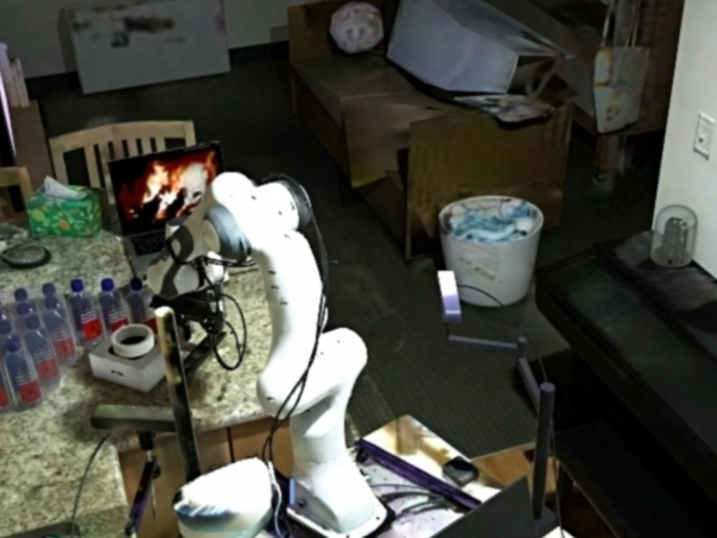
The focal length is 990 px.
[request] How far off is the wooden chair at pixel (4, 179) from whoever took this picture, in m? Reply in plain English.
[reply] In this image, the depth of the wooden chair at pixel (4, 179) is roughly 2.97 m.
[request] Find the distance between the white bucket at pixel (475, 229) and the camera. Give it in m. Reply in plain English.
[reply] Along the camera's viewing axis, the white bucket at pixel (475, 229) is 4.03 m out.
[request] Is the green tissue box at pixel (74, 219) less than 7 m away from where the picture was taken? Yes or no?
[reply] yes
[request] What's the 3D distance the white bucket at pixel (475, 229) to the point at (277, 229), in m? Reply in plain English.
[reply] The segment joining the white bucket at pixel (475, 229) and the point at (277, 229) has a length of 2.26 m.
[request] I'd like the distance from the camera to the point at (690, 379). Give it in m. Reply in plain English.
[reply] The distance from the camera to the point at (690, 379) comes out to 2.48 m.
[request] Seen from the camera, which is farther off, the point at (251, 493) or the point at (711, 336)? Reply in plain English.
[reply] Of the point at (251, 493) and the point at (711, 336), the one with the larger depth is the point at (711, 336).
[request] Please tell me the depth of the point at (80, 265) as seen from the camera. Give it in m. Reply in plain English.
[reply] The point at (80, 265) sits 2.64 m from the camera.
